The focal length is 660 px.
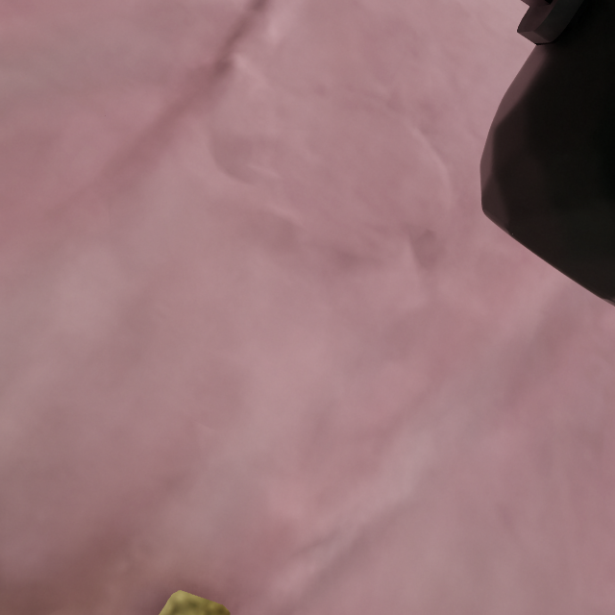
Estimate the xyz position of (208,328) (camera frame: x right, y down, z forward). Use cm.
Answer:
(-3.5, 0.7, 23.2)

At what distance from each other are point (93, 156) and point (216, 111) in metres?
0.056

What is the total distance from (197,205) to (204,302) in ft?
0.134

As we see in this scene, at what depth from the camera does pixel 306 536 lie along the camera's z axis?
215mm

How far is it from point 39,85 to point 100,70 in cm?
2.5

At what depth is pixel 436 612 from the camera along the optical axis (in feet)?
0.743

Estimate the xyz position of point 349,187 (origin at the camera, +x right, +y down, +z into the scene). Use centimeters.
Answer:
(1.8, -5.2, 28.5)

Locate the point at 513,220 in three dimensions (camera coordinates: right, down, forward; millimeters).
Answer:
(50, -21, 159)

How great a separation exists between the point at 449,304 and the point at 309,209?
2.85 inches

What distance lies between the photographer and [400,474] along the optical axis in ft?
0.791

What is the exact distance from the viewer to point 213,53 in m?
0.285

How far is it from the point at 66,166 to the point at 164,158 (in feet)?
0.118

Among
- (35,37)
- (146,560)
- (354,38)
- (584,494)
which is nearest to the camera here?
(146,560)

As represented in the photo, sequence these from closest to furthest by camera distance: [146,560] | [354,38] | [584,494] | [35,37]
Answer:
[146,560]
[35,37]
[584,494]
[354,38]

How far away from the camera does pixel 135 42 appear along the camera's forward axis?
26.8cm

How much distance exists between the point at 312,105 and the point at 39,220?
133 mm

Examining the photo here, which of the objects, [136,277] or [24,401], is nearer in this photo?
[24,401]

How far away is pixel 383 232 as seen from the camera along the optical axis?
0.283m

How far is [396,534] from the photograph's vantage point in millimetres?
232

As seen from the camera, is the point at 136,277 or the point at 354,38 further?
the point at 354,38

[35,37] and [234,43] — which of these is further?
[234,43]

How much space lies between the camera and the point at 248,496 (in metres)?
0.215

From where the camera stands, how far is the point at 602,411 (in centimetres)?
29.6
